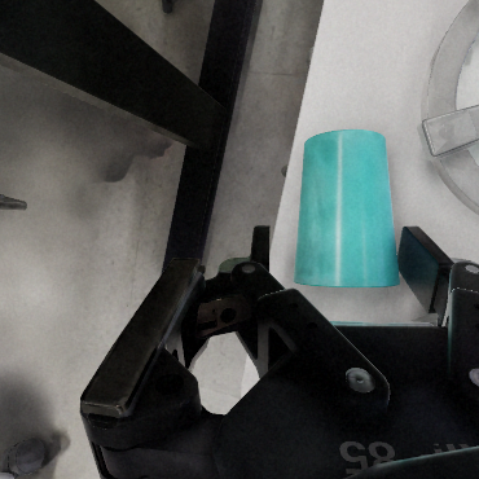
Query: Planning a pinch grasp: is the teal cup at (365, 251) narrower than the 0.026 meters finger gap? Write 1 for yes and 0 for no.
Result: 0
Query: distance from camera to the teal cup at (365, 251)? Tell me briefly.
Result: The distance from the camera to the teal cup at (365, 251) is 14.9 centimeters.
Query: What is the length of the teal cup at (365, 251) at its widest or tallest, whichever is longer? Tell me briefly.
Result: The true length of the teal cup at (365, 251), not its pixel size, is 6.7 centimeters.
